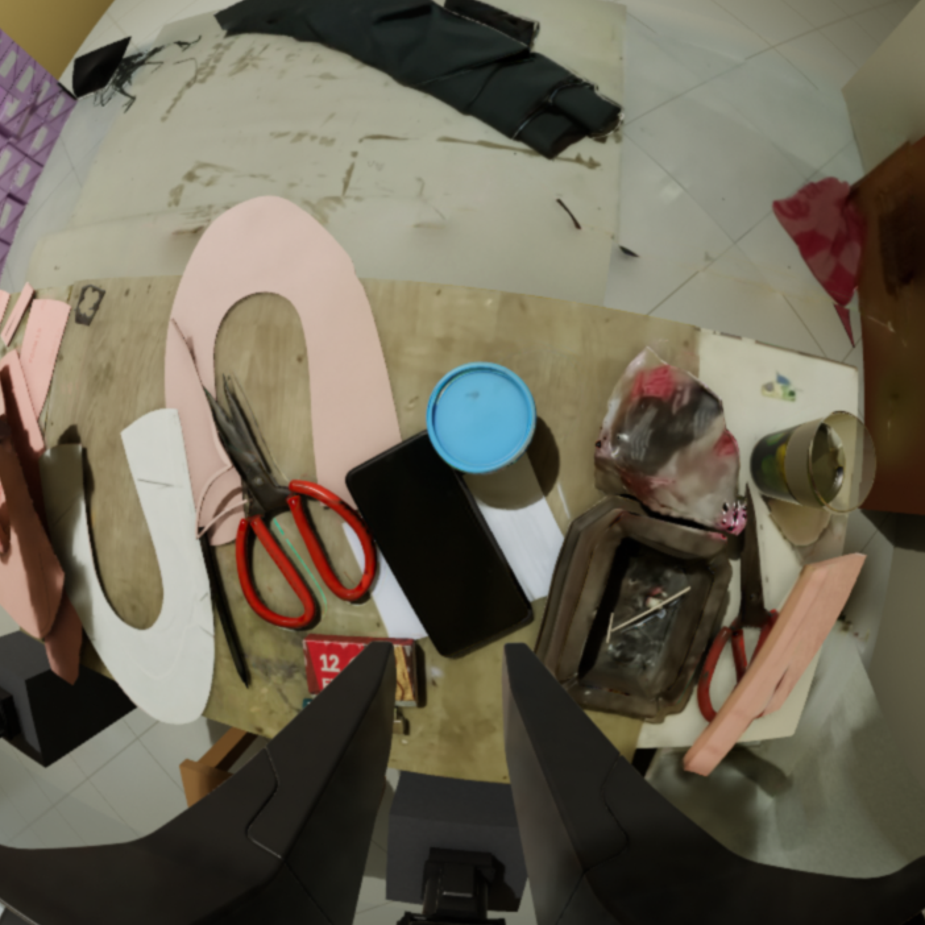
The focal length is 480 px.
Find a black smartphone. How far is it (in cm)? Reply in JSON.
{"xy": [423, 515], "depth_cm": 34.8}
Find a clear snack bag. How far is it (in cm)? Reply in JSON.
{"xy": [651, 411], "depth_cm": 31.0}
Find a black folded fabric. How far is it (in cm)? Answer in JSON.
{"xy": [390, 25], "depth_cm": 92.8}
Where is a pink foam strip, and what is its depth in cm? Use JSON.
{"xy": [809, 626], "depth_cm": 31.7}
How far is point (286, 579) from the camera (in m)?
0.348
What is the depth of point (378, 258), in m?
0.982
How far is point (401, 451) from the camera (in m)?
0.350
